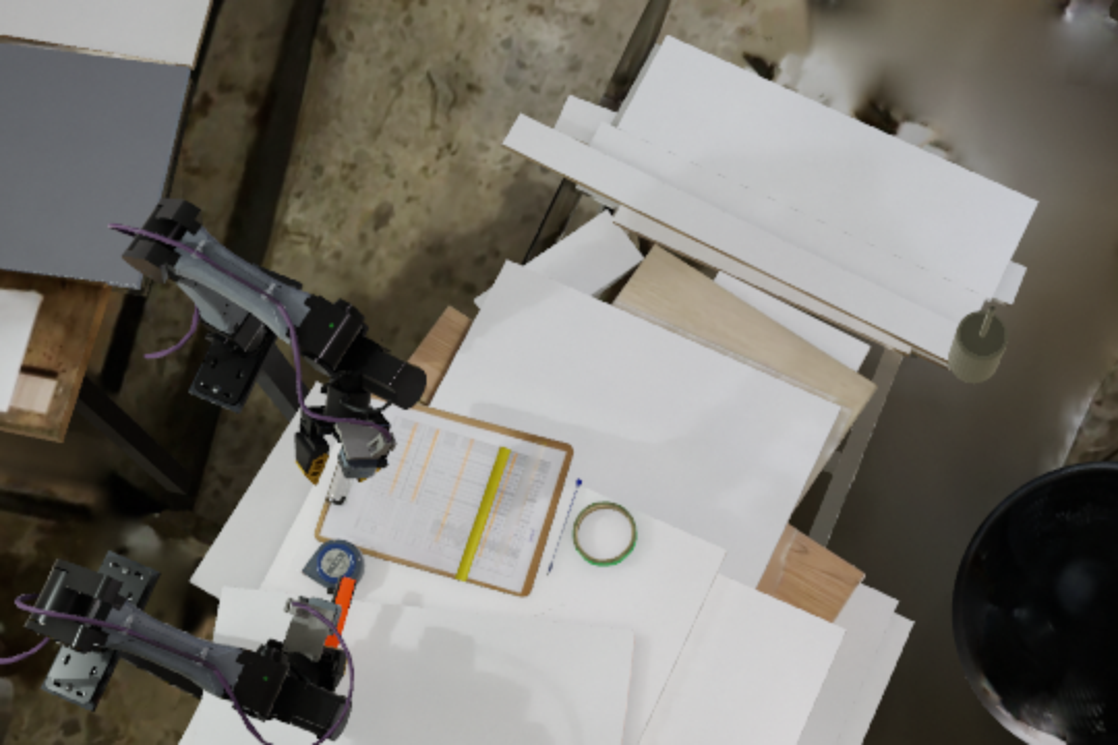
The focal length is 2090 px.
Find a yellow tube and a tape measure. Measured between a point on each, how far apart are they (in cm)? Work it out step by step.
Yellow tube: pixel (466, 563), depth ≈ 290.9 cm
Tape measure: pixel (326, 561), depth ≈ 288.6 cm
Offset in the image plane ≈ 19.2 cm
Depth offset = 290.9 - 288.6 = 2.3 cm
Straight-line distance = √(offset in the image plane² + depth offset²) = √(19.2² + 2.3²) = 19.3 cm
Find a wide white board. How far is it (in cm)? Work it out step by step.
Pixel: (827, 166)
Opposite edges: (642, 78), (1014, 251)
Size in the image = √((1014 - 642)² + (251 - 78)²) = 410 px
Physical size ≈ 66.3 cm
Distance from the camera = focal length · physical size / size in the image = 2090 · 66.3 / 410 = 338.0 cm
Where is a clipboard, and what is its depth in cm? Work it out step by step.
Pixel: (427, 454)
Opposite edges: (422, 570), (465, 416)
Size in the image = √((465 - 422)² + (570 - 416)²) = 160 px
Physical size ≈ 23.0 cm
Distance from the camera = focal length · physical size / size in the image = 2090 · 23.0 / 160 = 300.4 cm
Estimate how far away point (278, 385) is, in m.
3.172
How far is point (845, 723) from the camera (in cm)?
314.9
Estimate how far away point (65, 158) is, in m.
3.395
